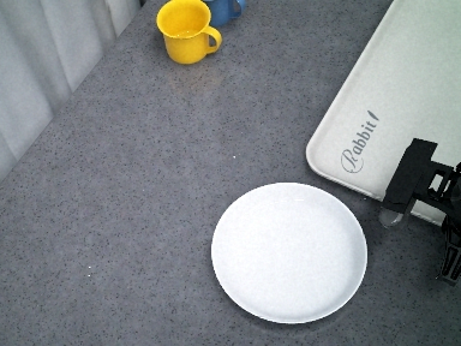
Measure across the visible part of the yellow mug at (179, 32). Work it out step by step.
Physical size ≈ 7.1 cm
Opposite edges: (164, 40), (209, 19)
Size in pixels = √((209 - 164)² + (40 - 19)²) = 50 px
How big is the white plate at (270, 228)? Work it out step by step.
Physical size ≈ 18.4 cm
Opposite edges: (211, 252), (367, 252)
Size in pixels = 367 - 211 = 156 px
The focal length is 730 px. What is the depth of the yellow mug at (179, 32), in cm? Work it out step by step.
Depth = focal length × physical size / size in pixels = 730 × 7.1 / 50 = 103.7 cm
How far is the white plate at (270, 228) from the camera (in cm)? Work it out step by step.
Depth = focal length × physical size / size in pixels = 730 × 18.4 / 156 = 86.1 cm
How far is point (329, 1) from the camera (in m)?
1.090
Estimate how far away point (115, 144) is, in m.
1.015
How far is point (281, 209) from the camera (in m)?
0.923
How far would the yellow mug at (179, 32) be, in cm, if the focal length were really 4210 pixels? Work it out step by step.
Depth = focal length × physical size / size in pixels = 4210 × 7.1 / 50 = 597.8 cm
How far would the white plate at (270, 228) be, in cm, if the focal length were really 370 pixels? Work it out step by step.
Depth = focal length × physical size / size in pixels = 370 × 18.4 / 156 = 43.6 cm
